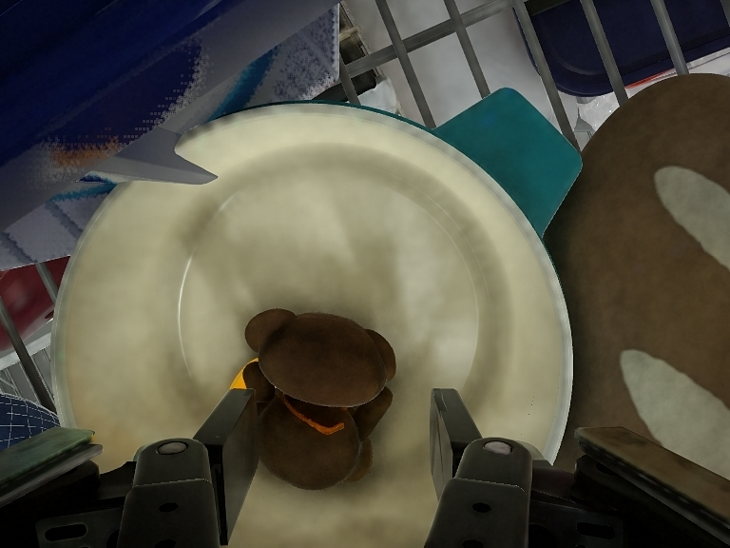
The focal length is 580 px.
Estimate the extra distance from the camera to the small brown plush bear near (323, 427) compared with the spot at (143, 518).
~9.1cm
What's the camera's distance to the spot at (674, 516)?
~8.5cm
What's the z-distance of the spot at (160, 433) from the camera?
~17.7cm
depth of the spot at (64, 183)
~7.0cm
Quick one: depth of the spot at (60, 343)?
~13.8cm
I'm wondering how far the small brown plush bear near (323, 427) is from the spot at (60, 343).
~7.2cm
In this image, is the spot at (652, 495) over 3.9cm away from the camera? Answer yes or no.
yes
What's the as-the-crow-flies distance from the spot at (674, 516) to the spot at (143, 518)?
~7.4cm
